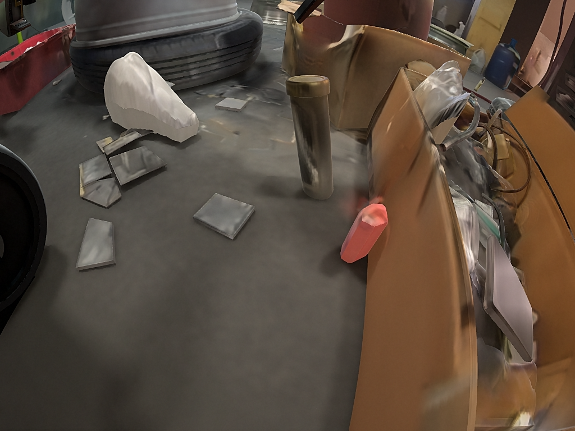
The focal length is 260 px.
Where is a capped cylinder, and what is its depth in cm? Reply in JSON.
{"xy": [314, 122], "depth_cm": 28.4}
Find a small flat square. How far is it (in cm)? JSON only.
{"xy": [230, 103], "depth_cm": 48.3}
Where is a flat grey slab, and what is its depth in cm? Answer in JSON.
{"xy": [100, 254], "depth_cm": 24.8}
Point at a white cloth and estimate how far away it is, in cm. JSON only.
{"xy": [128, 95], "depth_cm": 34.2}
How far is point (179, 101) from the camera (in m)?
0.391
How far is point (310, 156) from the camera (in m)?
0.315
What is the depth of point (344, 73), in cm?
40.3
